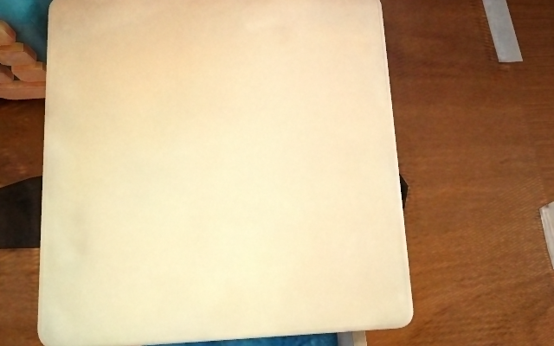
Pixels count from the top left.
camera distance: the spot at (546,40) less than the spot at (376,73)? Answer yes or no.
No
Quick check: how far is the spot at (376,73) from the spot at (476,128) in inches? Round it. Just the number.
6
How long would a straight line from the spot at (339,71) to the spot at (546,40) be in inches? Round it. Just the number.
8
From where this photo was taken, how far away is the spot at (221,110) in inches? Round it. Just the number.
8
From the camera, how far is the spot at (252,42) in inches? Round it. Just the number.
8
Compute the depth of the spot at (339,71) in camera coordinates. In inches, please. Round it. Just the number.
8
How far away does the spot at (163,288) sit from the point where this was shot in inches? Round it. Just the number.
7
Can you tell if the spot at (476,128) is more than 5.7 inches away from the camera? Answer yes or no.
Yes
